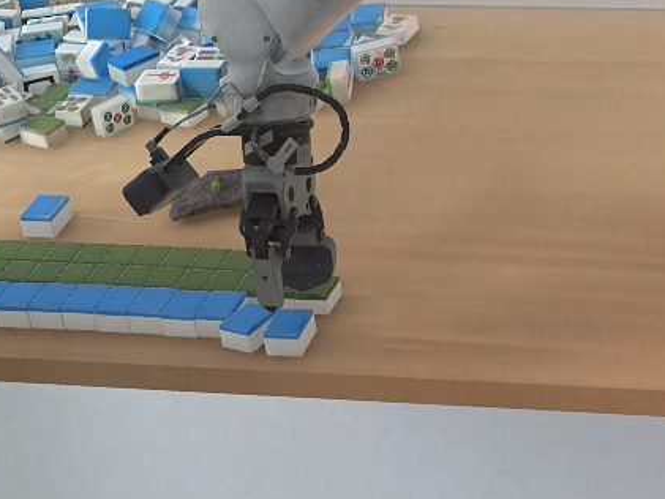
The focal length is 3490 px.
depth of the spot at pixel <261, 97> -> Approximately 2.79 meters.
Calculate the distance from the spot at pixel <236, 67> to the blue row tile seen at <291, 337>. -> Roughly 0.24 meters in a straight line.
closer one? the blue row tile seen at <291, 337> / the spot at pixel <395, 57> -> It's the blue row tile seen at <291, 337>.
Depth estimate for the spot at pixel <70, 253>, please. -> Its depth is about 3.09 meters.
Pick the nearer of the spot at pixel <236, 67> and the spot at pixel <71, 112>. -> It looks like the spot at pixel <236, 67> is nearer.
